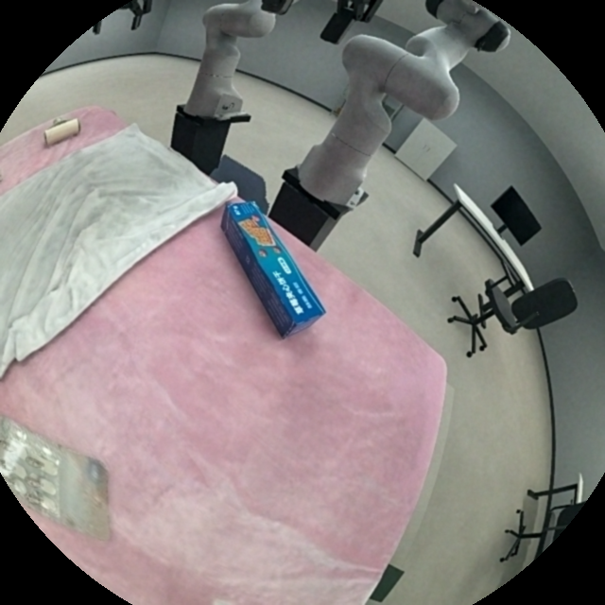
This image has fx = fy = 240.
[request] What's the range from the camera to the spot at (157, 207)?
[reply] 32.2 cm
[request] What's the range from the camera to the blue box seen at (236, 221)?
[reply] 31.8 cm
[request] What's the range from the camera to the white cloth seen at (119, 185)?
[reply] 31.1 cm
